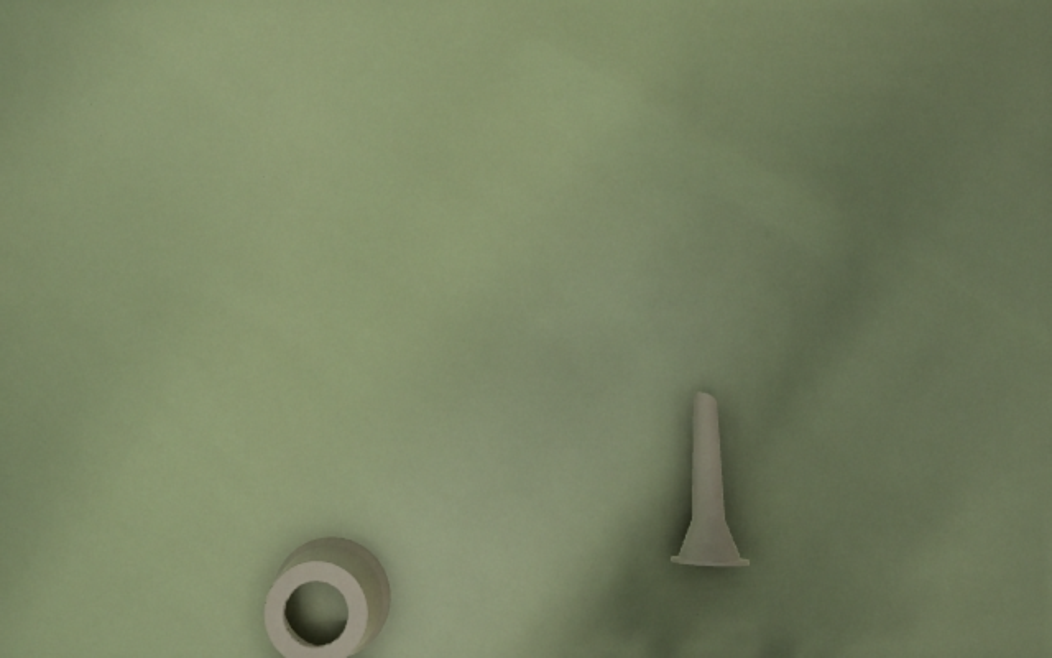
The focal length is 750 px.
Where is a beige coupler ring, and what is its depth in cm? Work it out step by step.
Location: (365, 622)
Edges: (266, 597), (390, 597)
Apparent size = 390 - 266 = 124 px
Physical size: about 3.5 cm
Depth = focal length * physical size / apparent size = 750 * 3.5 / 124 = 21.2 cm
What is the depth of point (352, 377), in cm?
22.8
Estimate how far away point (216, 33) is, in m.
0.235
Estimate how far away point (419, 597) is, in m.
0.224
